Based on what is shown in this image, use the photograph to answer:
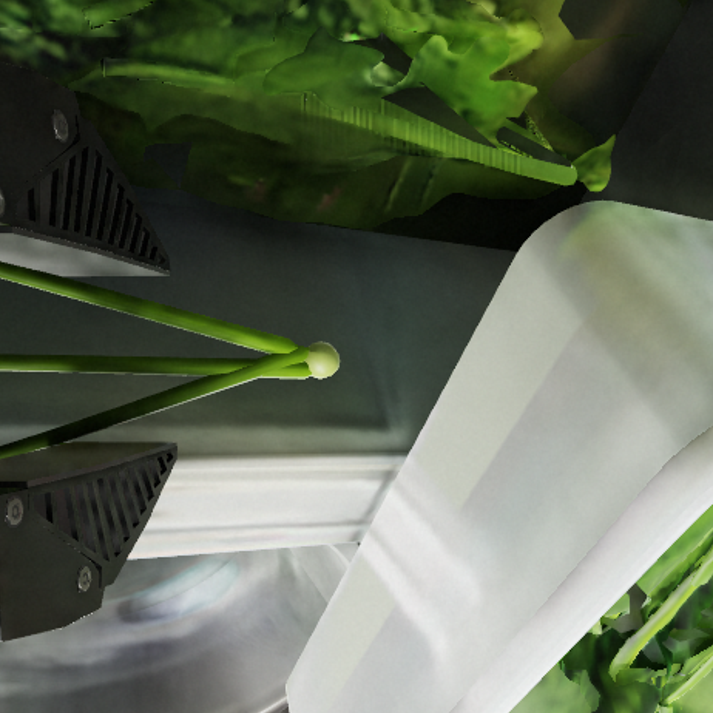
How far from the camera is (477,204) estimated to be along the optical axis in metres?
0.383

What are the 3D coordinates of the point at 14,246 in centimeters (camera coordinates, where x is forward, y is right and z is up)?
(16.0, -6.2, 1.9)

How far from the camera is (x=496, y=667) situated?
0.633ft

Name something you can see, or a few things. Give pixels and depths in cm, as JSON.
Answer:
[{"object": "white container", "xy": [576, 380], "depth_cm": 18.5}]

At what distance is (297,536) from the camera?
28.9cm

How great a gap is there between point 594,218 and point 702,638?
14.4cm

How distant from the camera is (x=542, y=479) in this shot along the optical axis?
194 millimetres

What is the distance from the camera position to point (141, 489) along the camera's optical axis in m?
0.184

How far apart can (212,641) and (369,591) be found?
438mm

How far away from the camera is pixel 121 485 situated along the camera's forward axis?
17.5 centimetres

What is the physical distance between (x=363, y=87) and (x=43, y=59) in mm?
104

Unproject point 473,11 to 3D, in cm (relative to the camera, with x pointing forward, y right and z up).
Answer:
(31.0, 4.5, 12.4)

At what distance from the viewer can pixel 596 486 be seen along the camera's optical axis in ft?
0.573

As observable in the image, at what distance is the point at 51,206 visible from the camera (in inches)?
6.17
